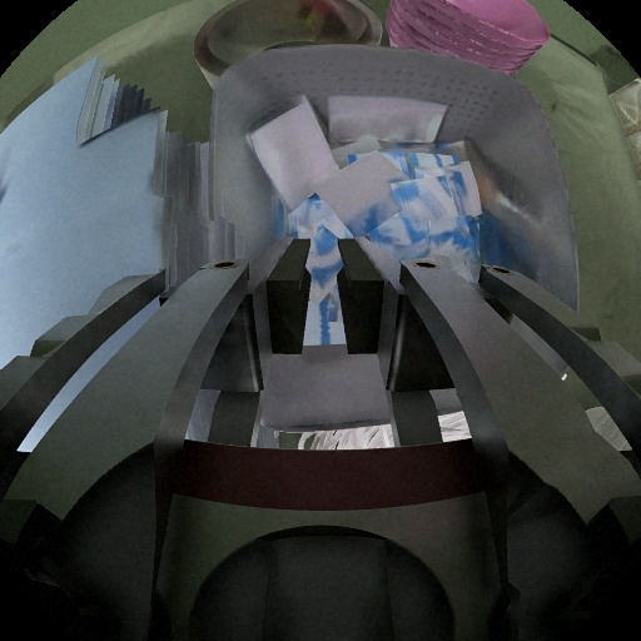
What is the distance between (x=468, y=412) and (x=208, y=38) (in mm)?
176

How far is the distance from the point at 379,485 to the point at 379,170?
0.138m

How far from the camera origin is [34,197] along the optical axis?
0.048 metres

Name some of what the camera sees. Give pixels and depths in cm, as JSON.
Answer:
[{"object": "small white card", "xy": [309, 163], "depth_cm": 11.5}, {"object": "small wrapped packet", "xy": [458, 239], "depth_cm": 12.4}]

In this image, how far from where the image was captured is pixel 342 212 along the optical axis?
12.3 centimetres

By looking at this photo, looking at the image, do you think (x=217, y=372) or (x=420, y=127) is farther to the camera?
(x=420, y=127)

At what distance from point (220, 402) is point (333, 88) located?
0.395ft

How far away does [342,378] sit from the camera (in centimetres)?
11.8

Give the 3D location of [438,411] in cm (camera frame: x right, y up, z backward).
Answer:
(3.8, -2.9, -8.0)

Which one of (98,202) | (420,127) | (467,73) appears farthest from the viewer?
(420,127)

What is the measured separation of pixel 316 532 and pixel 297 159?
0.427 feet

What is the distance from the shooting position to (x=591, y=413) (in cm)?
12.8

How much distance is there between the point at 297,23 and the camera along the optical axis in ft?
0.334

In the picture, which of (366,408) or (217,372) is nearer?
(217,372)

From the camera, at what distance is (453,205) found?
12.2cm

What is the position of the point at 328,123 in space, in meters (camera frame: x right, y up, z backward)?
(0.004, 0.093, -0.107)

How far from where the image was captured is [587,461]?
10 mm

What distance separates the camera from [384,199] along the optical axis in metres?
0.123
